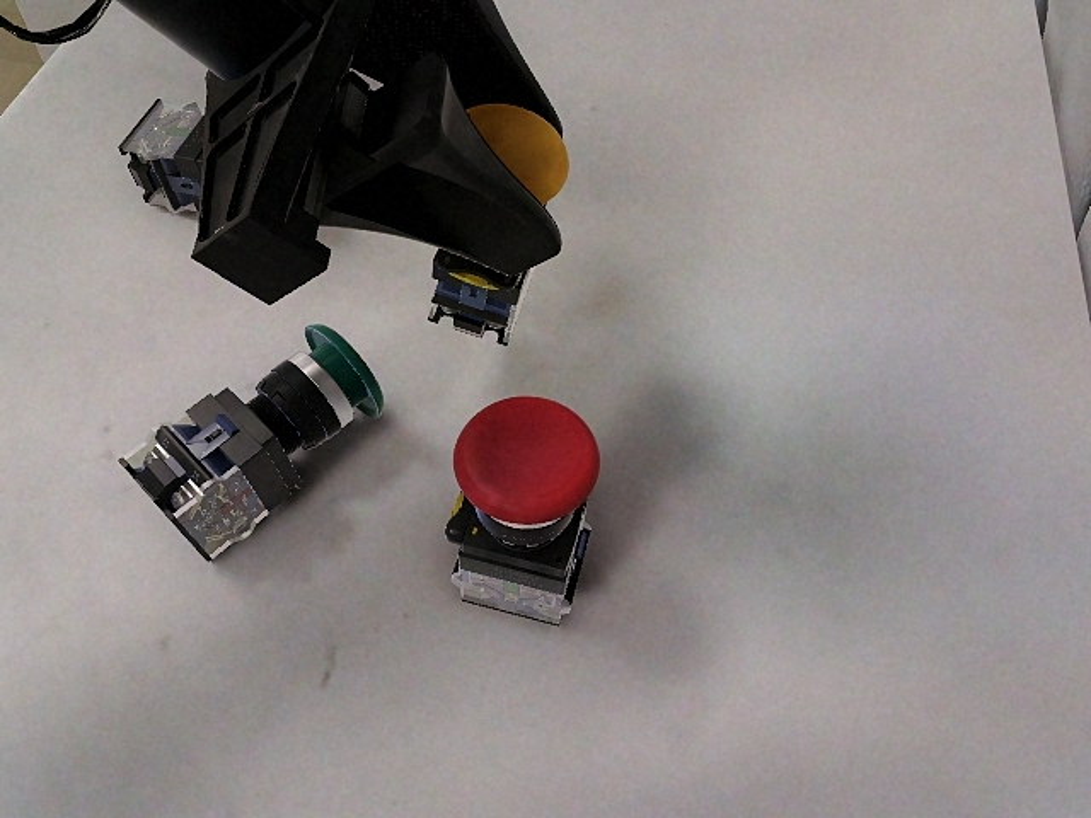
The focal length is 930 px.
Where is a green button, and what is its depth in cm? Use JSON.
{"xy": [202, 460], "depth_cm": 28.1}
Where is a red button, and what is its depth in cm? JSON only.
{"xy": [541, 500], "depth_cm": 23.2}
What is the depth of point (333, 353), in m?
0.30
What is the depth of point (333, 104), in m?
0.21
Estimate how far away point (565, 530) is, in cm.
26.9
